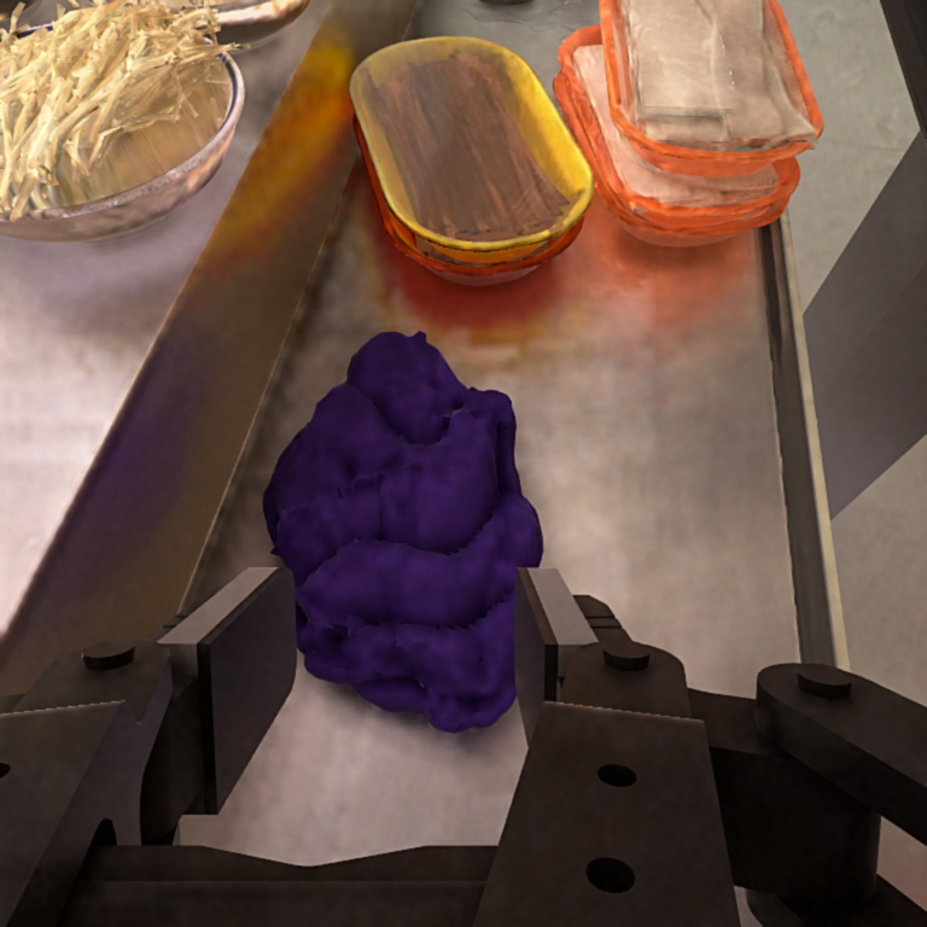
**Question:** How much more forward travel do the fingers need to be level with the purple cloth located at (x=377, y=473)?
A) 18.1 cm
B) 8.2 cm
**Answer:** A) 18.1 cm

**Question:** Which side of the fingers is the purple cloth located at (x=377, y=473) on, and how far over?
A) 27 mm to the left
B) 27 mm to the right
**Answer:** A) 27 mm to the left

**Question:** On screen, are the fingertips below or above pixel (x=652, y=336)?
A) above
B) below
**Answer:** B) below

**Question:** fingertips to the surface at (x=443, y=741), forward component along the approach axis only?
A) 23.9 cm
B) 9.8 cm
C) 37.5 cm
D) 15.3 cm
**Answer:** D) 15.3 cm

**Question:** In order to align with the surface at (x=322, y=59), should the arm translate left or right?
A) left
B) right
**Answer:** A) left

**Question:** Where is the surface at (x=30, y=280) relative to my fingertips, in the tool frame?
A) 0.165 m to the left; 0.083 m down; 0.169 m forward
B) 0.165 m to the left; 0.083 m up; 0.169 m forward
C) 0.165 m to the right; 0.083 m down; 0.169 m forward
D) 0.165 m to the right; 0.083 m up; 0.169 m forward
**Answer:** B) 0.165 m to the left; 0.083 m up; 0.169 m forward

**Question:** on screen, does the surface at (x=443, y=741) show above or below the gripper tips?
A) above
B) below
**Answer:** B) below

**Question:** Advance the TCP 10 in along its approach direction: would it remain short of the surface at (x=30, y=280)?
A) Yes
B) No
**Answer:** B) No

